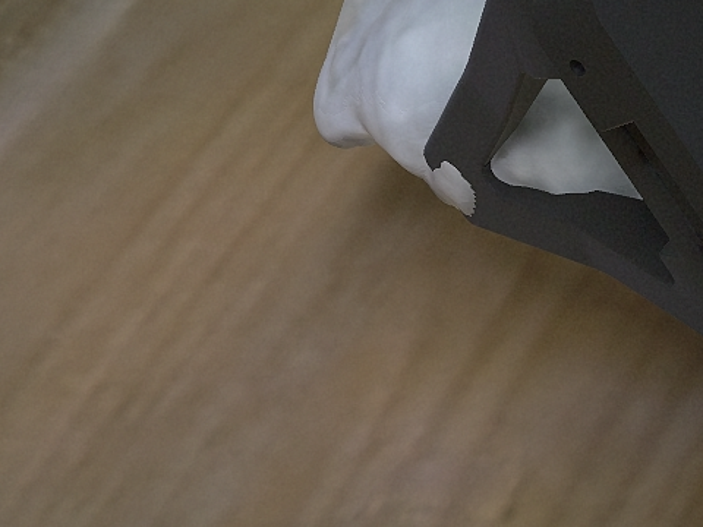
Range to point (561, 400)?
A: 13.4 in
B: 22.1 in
B
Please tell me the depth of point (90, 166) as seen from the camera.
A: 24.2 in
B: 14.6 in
A
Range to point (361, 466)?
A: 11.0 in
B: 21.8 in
B
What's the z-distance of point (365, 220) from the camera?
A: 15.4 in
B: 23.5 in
B
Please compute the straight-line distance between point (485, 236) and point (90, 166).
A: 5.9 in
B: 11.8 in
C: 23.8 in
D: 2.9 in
D
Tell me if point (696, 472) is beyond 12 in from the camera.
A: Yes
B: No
A
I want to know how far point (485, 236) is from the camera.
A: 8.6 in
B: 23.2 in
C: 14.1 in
B
